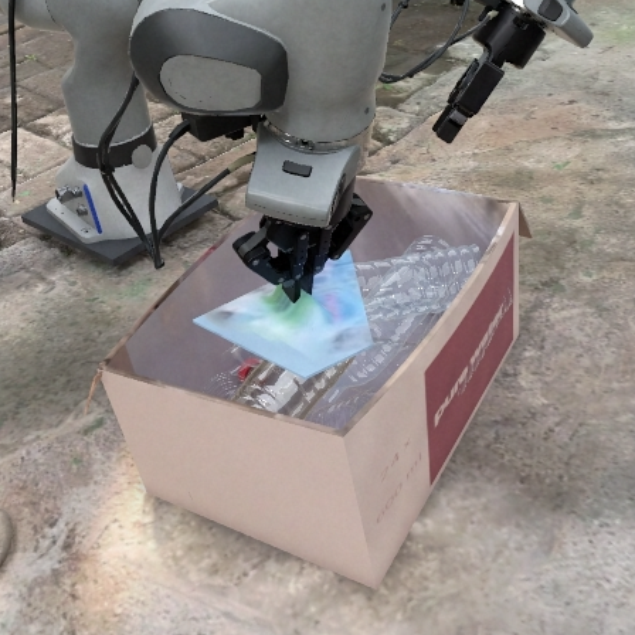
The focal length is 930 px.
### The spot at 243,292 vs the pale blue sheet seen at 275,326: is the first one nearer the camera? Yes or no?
No

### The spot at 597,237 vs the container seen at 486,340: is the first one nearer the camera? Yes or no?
No

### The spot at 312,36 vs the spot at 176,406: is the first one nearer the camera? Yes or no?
Yes

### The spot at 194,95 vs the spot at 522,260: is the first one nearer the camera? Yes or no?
Yes

